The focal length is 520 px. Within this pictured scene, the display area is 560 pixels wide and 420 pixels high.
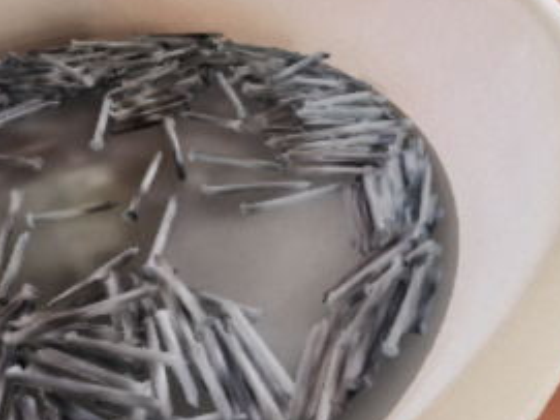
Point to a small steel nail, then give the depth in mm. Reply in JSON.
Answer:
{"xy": [11, 276], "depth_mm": 100}

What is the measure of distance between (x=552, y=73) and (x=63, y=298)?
8.9cm

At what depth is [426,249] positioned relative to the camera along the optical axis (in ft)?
0.309

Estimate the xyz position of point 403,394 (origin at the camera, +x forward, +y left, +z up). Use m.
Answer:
(0.079, -0.019, -0.028)

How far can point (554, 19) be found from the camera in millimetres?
84

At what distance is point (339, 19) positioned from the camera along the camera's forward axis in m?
0.144

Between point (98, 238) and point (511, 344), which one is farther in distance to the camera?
point (98, 238)

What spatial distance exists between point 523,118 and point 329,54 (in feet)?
0.242

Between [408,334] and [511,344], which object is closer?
[511,344]

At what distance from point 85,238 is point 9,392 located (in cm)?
3.1

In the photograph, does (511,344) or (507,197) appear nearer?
(511,344)

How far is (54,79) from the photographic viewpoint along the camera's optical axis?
0.142 metres

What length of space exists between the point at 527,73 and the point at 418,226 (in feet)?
0.114

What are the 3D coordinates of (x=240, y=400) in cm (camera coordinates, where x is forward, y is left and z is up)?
(7.9, 0.5, -2.8)

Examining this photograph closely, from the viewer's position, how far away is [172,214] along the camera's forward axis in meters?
0.108

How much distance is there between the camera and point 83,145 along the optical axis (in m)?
0.129

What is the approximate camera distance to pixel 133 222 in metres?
0.110

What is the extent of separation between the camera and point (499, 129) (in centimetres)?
9.5
